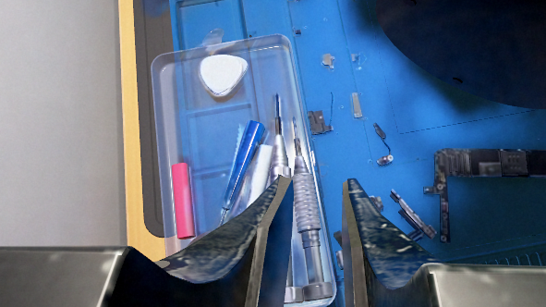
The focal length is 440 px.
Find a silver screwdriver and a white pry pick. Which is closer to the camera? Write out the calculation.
Silver screwdriver: pixel (302, 212), depth ~ 25.7 cm
White pry pick: pixel (214, 75), depth ~ 29.6 cm
Comparison: 25.7 < 29.6
Answer: silver screwdriver
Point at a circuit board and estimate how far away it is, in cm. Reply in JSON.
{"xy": [488, 158], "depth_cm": 28.3}
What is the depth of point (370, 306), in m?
0.081
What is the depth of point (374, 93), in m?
0.304
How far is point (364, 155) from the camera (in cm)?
29.1
